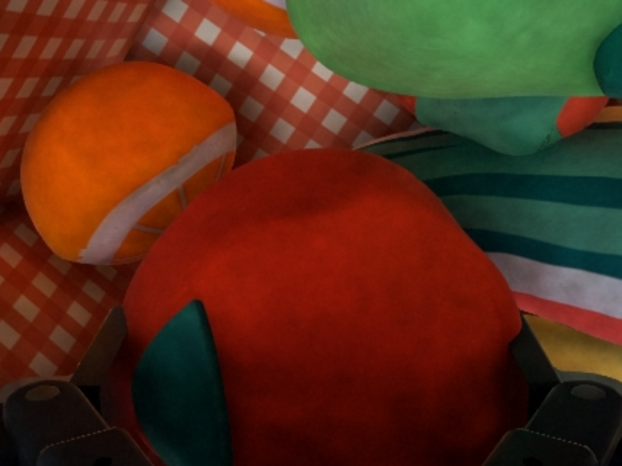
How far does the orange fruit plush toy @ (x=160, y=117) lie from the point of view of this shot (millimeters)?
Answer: 189 mm
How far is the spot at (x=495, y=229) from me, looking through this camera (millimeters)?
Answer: 191 mm
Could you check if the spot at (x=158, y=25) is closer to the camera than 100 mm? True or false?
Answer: false
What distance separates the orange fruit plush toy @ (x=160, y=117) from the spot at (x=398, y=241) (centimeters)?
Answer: 7.1 cm
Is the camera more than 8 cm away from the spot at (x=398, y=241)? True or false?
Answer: true
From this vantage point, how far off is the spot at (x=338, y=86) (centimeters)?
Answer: 23.7 cm
